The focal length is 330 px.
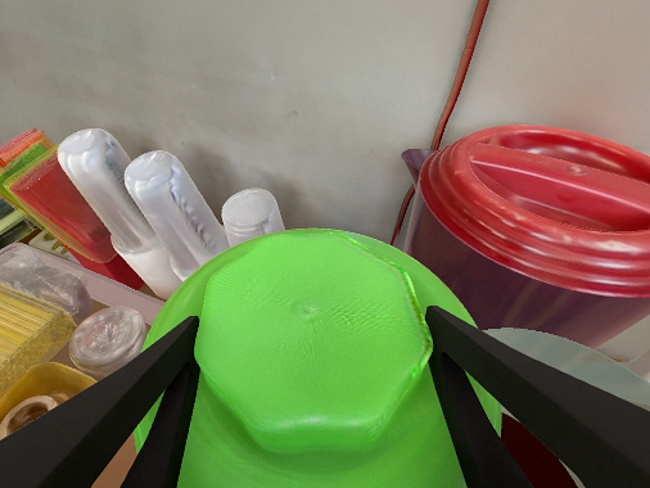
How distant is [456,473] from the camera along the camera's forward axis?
3.86 inches

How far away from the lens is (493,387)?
0.077 meters

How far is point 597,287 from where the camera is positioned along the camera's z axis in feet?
0.602

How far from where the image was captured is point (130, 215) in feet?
1.224

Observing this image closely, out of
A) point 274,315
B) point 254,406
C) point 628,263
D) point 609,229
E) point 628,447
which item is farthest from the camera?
point 609,229

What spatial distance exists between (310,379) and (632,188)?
0.768ft

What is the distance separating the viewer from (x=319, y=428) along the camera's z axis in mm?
87

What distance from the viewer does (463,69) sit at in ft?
0.918

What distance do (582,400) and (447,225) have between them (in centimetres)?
16.1

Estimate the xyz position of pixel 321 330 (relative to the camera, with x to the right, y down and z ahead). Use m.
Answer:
(-0.002, 0.028, 0.106)

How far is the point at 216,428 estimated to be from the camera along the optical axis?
0.103 meters

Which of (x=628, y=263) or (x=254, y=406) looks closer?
(x=254, y=406)

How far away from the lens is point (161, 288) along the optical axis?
48.6 cm

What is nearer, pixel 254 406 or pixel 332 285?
pixel 254 406

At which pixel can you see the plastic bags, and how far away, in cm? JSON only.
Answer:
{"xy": [17, 265], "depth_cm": 48.3}

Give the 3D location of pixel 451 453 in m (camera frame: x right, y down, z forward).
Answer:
(0.036, 0.061, 0.101)

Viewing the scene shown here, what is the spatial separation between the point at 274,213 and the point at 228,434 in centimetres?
24.5
